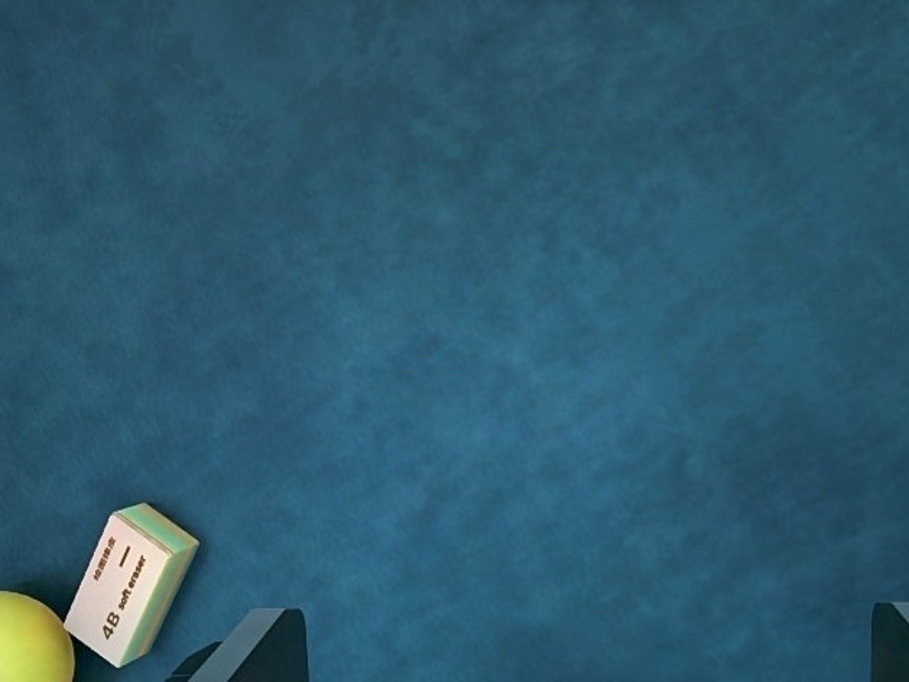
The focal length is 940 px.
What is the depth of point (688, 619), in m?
0.251
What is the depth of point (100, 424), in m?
0.304
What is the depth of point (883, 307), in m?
0.232
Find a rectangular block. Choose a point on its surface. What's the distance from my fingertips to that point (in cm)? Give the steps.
Where the fingertips would meet: at (585, 648), depth: about 14.9 cm
Rectangular block: at (127, 597), depth: about 28.6 cm
Ahead = object depth - fingertip depth = 28.6 - 14.9 = 13.7 cm
Right of the fingertips: about -13.3 cm
Down from the fingertips: about 2.9 cm
Total distance = sqrt(ahead^2 + right^2 + down^2) = sqrt(13.7^2 + (-13.3)^2 + 2.9^2) = 19.3 cm
